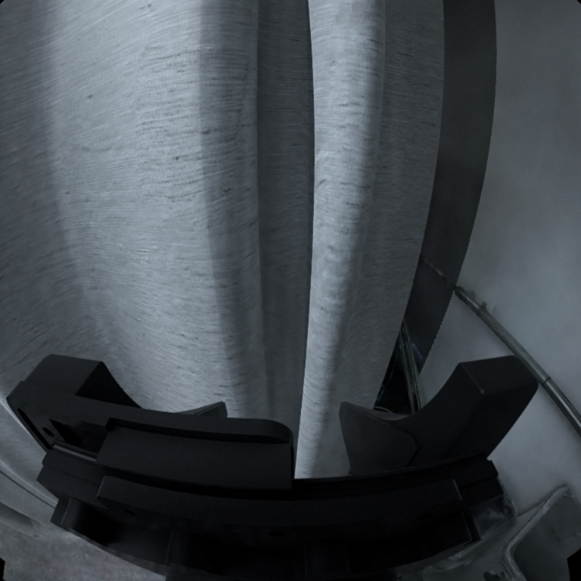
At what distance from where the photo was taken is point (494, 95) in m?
0.631

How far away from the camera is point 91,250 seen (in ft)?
0.675

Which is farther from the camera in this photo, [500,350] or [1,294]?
[500,350]

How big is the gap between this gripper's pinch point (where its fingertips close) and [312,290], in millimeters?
91

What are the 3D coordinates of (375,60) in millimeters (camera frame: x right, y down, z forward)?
(46, -125, 112)

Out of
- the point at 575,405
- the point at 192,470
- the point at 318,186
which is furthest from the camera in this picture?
the point at 575,405

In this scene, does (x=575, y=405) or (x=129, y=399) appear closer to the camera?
(x=129, y=399)

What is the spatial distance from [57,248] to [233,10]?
243mm

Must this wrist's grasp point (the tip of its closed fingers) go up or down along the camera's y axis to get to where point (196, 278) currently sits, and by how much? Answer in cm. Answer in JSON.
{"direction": "up", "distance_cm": 7.7}

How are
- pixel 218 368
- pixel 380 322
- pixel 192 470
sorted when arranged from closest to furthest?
pixel 192 470, pixel 218 368, pixel 380 322

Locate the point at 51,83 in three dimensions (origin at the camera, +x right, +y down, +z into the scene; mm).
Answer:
(-196, -169, 124)

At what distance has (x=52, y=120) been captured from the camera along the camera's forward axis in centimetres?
14.2

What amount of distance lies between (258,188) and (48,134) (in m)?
0.197

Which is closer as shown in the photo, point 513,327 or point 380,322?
point 380,322

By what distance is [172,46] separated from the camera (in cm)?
10.8

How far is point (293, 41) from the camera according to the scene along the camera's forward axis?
0.574 ft

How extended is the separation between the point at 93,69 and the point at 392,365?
1.876 m

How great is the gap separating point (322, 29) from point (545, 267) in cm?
92.3

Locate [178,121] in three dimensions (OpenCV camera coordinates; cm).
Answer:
(-6.5, -9.8, 13.3)

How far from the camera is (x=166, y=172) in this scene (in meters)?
0.151

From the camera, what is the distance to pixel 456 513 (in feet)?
0.093

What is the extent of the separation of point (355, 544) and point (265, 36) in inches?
11.02

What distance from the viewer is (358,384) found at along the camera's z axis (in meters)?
0.472

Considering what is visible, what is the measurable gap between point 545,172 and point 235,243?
0.939 metres

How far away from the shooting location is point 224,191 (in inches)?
6.31

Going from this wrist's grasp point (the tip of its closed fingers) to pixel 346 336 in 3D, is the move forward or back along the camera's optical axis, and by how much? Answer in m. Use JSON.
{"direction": "forward", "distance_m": 0.070}

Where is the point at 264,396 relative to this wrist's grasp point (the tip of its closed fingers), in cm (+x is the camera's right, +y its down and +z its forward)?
(-2.5, 5.1, 14.9)
